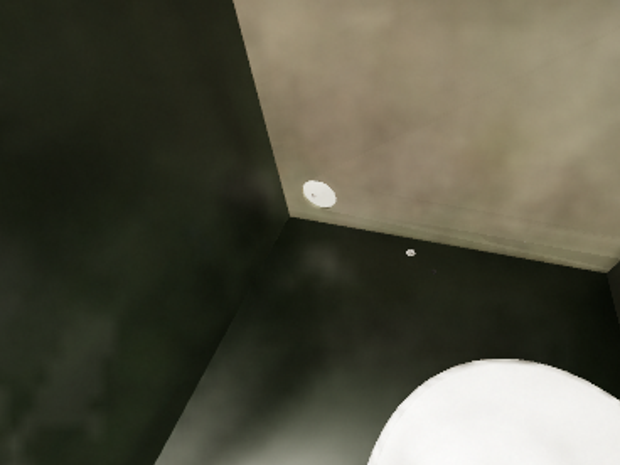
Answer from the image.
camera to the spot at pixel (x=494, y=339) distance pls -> 0.190 metres
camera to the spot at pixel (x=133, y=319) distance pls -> 0.162 metres
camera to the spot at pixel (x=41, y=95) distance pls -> 0.126 metres
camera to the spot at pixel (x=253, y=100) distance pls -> 0.235 metres
